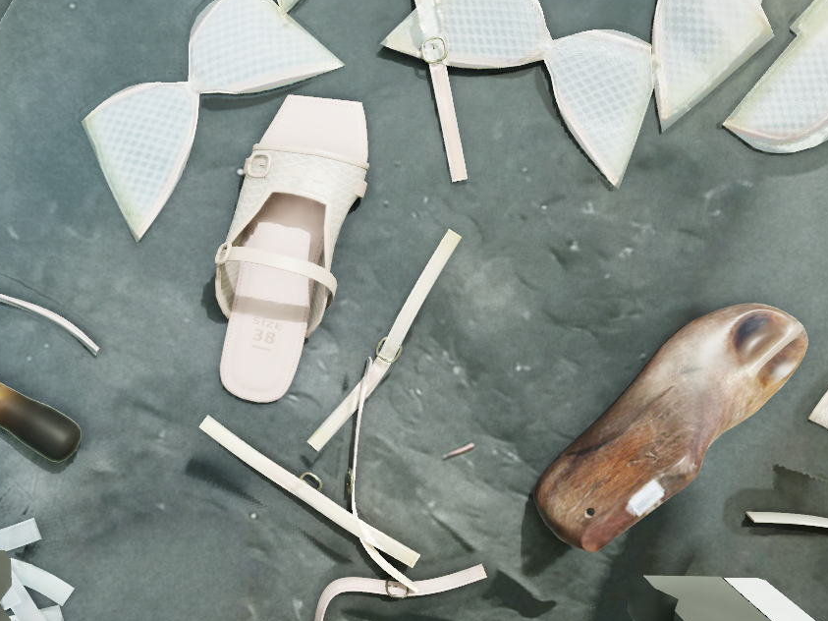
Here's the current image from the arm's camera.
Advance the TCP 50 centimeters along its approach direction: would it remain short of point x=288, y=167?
no
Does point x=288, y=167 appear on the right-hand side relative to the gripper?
no
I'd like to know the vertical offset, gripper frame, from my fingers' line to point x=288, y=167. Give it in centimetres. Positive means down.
-9.7
